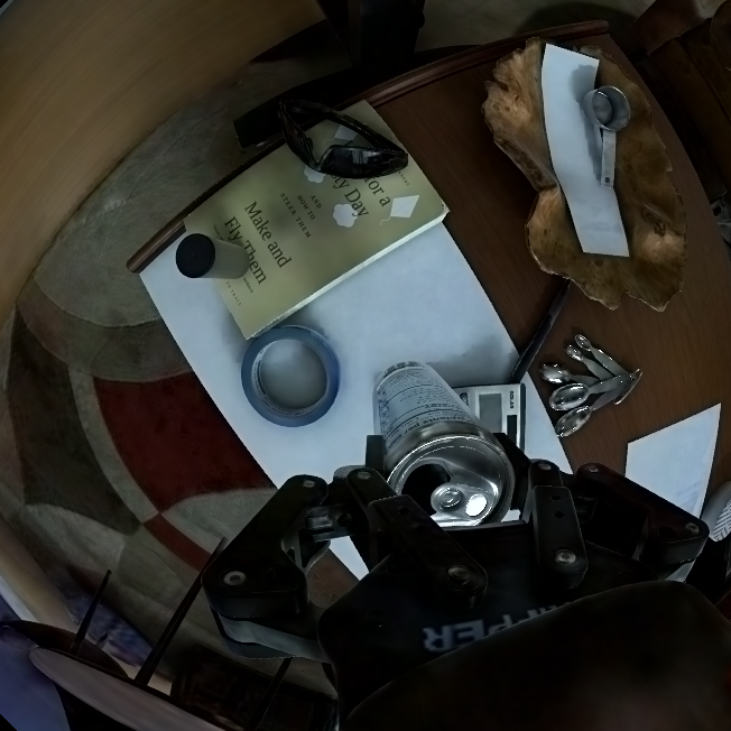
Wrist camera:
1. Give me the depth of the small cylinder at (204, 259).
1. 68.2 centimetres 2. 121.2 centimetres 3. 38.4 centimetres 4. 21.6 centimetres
4
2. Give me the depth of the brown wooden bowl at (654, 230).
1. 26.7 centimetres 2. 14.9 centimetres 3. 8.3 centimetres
1
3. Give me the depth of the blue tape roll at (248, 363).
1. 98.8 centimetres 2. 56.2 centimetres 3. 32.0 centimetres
3
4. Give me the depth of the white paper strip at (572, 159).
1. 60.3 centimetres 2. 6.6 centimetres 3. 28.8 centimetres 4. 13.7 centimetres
3
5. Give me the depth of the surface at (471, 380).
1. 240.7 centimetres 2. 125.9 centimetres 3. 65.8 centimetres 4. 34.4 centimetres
4
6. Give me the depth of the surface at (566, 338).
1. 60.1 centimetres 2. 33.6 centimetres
2
